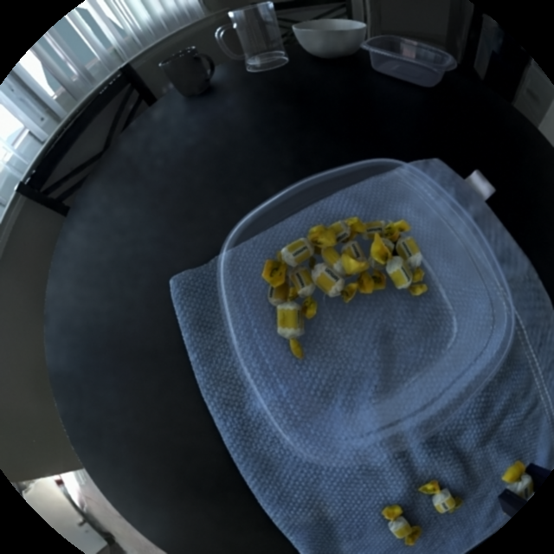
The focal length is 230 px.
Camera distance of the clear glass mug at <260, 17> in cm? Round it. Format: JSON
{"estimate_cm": 24}

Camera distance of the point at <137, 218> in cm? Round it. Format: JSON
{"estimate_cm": 27}

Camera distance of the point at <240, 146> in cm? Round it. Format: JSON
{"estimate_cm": 27}

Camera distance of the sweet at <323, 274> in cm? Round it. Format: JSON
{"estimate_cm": 17}

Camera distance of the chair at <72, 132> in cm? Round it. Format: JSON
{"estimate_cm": 37}

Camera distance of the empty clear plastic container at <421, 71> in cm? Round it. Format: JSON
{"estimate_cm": 22}

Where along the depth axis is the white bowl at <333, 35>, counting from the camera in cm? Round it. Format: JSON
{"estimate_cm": 25}

